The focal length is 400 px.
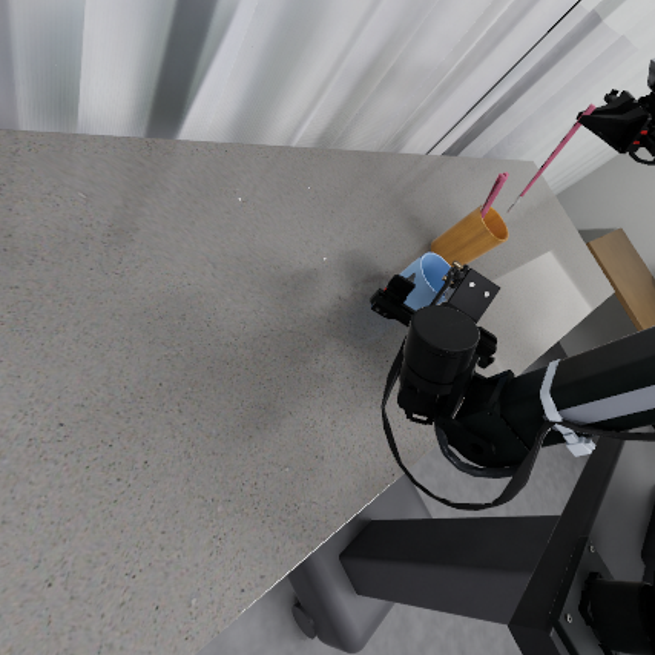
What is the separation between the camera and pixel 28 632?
1.068 feet

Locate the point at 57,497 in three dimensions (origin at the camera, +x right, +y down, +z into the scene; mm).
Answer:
(-222, 138, 359)

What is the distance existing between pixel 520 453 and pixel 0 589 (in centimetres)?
41.7

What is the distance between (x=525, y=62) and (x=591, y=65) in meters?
0.392

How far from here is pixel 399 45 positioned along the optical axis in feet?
2.007

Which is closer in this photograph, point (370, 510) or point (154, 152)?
point (154, 152)

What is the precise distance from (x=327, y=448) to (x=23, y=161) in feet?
1.539

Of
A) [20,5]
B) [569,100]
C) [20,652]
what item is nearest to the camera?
[20,652]

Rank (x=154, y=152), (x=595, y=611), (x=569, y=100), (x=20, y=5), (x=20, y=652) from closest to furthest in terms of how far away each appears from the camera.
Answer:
(x=20, y=652) < (x=20, y=5) < (x=595, y=611) < (x=154, y=152) < (x=569, y=100)

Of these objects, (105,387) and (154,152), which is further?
(154,152)

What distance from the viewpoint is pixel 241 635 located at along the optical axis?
1.198 meters

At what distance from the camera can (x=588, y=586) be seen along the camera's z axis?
0.440 m

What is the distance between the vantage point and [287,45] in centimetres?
53.1

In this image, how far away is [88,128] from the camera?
53.9cm

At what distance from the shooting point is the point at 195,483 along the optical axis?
417mm

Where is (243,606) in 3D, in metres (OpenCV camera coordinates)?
(-0.076, 0.259, 0.402)

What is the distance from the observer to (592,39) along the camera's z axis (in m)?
0.828

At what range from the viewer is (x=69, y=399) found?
0.386 meters

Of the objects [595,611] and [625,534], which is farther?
[625,534]

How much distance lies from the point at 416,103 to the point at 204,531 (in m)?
0.829

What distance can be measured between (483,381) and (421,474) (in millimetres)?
1475

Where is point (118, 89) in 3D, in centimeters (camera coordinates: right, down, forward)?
(-26.1, -30.4, 49.8)

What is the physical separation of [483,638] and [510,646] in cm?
15.4
